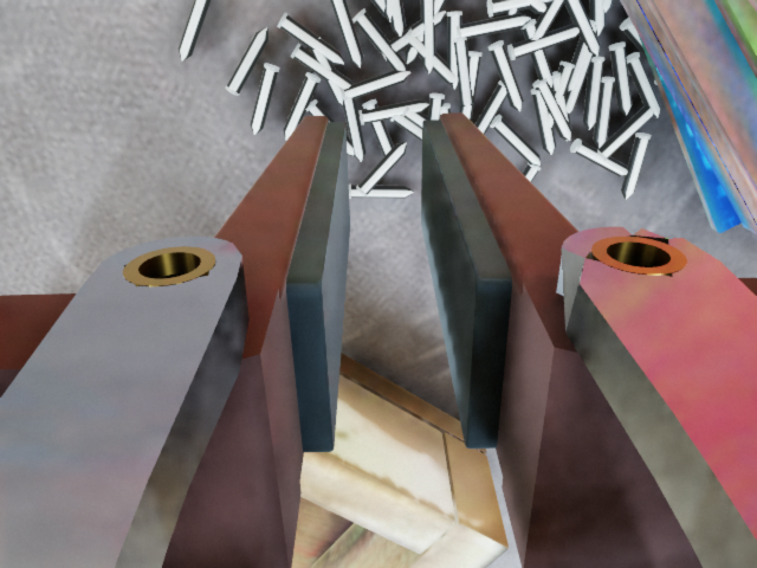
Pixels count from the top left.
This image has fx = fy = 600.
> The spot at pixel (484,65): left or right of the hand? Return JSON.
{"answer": "right"}
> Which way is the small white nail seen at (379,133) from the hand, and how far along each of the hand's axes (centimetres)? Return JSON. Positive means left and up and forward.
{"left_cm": 0.1, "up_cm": 0.3, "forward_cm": 2.2}
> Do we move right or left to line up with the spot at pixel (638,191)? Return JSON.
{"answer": "right"}
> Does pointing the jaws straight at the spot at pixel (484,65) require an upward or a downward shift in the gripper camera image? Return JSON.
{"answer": "up"}
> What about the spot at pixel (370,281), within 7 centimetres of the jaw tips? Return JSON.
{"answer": true}
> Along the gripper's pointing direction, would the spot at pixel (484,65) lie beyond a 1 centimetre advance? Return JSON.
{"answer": true}
